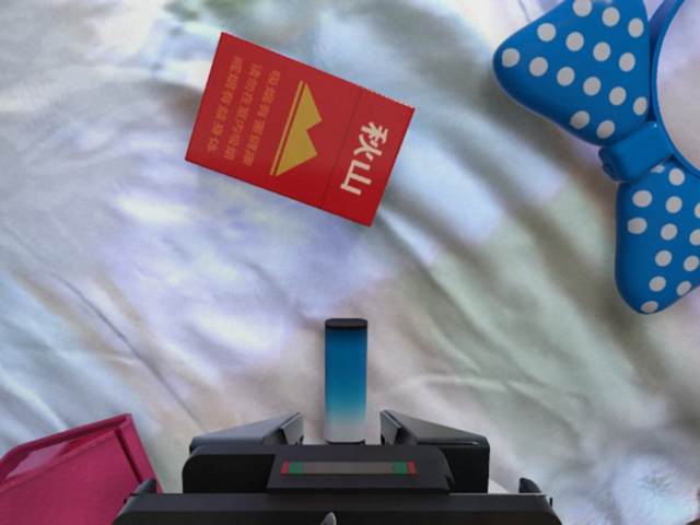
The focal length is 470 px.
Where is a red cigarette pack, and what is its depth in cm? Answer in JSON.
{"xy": [253, 126], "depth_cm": 20.1}
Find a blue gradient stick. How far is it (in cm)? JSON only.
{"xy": [347, 397], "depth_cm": 24.2}
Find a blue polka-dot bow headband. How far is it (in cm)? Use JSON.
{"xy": [656, 258], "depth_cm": 22.7}
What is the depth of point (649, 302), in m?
0.233
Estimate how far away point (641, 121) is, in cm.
21.6
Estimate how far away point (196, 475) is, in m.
0.126
